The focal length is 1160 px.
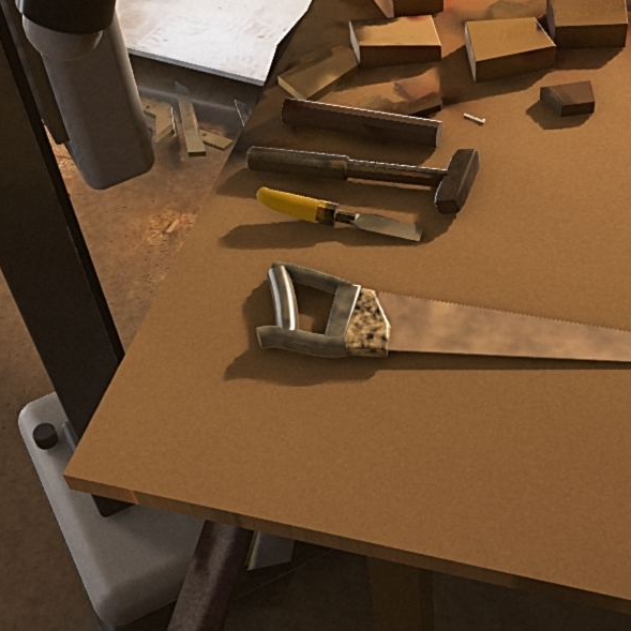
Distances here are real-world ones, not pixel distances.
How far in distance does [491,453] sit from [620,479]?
13.5cm

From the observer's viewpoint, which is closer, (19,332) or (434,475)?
(434,475)

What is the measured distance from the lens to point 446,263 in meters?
1.413

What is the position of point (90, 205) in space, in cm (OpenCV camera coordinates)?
(-51.7, -25.3, 267.5)

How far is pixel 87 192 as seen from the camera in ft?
8.870

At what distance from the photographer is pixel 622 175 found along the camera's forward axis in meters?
1.481

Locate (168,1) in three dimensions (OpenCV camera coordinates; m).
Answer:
(-0.367, -0.786, 2.918)

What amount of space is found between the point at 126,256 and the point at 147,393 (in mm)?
1270

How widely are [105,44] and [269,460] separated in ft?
1.622

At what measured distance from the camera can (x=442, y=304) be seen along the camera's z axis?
53.48 inches

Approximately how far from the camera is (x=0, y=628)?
2.011m

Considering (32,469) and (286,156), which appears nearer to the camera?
(286,156)

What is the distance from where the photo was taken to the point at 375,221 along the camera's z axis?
1454mm

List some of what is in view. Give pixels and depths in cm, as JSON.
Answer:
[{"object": "offcut", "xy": [567, 103], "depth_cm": 154.9}, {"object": "hammer", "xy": [455, 173], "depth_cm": 146.6}, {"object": "wooden block", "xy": [384, 35], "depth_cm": 165.4}, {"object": "chisel", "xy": [295, 210], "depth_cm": 145.9}, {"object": "hand saw", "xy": [462, 326], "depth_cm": 133.5}]

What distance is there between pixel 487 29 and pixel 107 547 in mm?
997

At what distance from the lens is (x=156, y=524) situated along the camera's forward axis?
1893 millimetres

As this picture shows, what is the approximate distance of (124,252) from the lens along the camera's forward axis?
2567 millimetres
